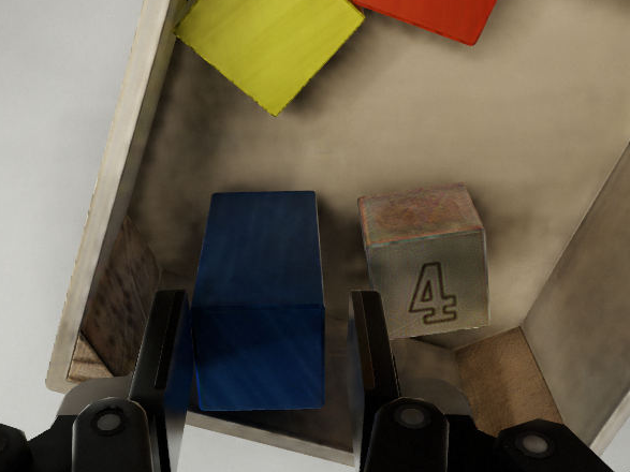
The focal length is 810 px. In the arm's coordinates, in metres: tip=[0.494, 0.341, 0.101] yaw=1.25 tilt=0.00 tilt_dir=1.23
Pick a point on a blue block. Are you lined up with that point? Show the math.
Blue block: pixel (242, 273)
Spot straight below the gripper: (271, 207)
Error right in the image ≈ -0.006 m
Error up in the image ≈ 0.005 m (measured in the arm's xy plane; from this camera angle, the point appears below the landing spot)
Image right, in the arm's axes = (cos(yaw), sin(yaw)) = (cos(1.25), sin(1.25)) = (0.315, 0.949)
Image up, in the arm's axes = (-sin(yaw), cos(yaw)) = (-0.949, 0.315)
Move = error right × image right + error up × image up = -0.006 × (0.315, 0.949) + 0.005 × (-0.949, 0.315) = (-0.007, -0.004) m
Target = tip + move = (0.494, 0.341) + (-0.007, -0.004) = (0.487, 0.337) m
Distance to move = √((-0.007)² + (-0.004)²) = 0.008 m
Lined up (within 0.02 m)? 0.008 < 0.02, so yes
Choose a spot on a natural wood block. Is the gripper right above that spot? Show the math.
Natural wood block: pixel (435, 263)
Spot straight below the gripper: (271, 207)
Error right in the image ≈ 0.040 m
Error up in the image ≈ -0.001 m
Image right, in the arm's axes = (cos(yaw), sin(yaw)) = (cos(1.25), sin(1.25)) = (0.315, 0.949)
Image up, in the arm's axes = (-sin(yaw), cos(yaw)) = (-0.949, 0.315)
Move = error right × image right + error up × image up = 0.040 × (0.315, 0.949) + (-0.001) × (-0.949, 0.315) = (0.014, 0.038) m
Target = tip + move = (0.494, 0.341) + (0.014, 0.038) = (0.508, 0.379) m
Distance to move = √(0.014² + 0.038²) = 0.040 m
Lined up (within 0.02 m)? 0.040 ≥ 0.02, so no
